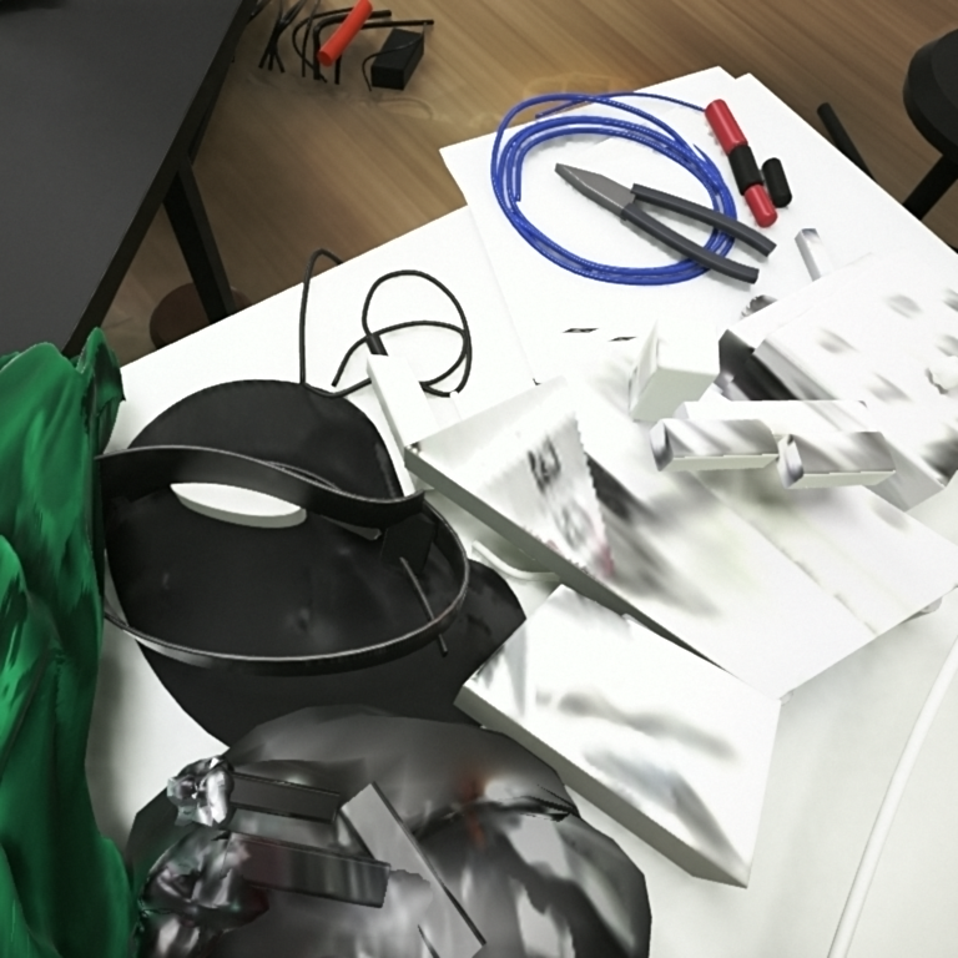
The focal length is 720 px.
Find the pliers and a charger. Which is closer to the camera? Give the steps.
Pliers: at (595, 192), depth ≈ 62.8 cm
Charger: at (406, 412), depth ≈ 50.4 cm
Comparison: 50.4 < 62.8
Answer: charger
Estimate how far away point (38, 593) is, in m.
0.353
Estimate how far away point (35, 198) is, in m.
0.553
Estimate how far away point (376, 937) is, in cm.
34.8
